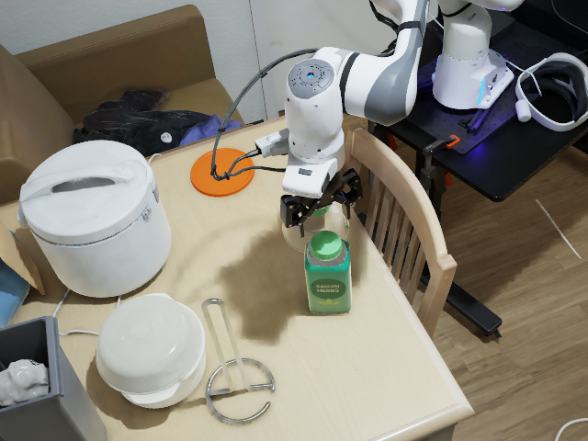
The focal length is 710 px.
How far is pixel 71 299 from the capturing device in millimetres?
1531

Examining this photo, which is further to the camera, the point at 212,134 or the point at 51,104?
the point at 51,104

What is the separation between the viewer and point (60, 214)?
1373 millimetres

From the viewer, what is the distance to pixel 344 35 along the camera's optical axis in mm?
2846

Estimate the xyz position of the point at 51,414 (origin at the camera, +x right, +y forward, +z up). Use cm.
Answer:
(-35.3, 103.3, -28.4)

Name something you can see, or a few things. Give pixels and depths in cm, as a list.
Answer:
- silver paper towel holder (242, 371): 129.8 cm
- wooden chair (412, 205): 153.0 cm
- headset (564, 78): 181.7 cm
- white rice cooker (96, 204): 138.7 cm
- white domed kitchenware (141, 363): 125.8 cm

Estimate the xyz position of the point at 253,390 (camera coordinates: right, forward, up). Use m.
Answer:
(-0.079, 1.360, -0.326)

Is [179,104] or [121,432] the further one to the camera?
[179,104]

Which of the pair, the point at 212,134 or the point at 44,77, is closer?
the point at 212,134

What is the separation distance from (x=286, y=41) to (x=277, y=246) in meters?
1.415

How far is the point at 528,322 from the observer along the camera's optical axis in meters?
2.283

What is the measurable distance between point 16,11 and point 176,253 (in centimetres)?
111.1

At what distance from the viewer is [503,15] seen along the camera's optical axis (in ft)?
6.665

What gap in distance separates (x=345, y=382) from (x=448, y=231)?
1306 millimetres

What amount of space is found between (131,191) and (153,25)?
43.18 inches

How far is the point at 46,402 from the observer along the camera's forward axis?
39.52 inches

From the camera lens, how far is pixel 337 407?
1324 millimetres

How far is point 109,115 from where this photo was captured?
2.239 metres
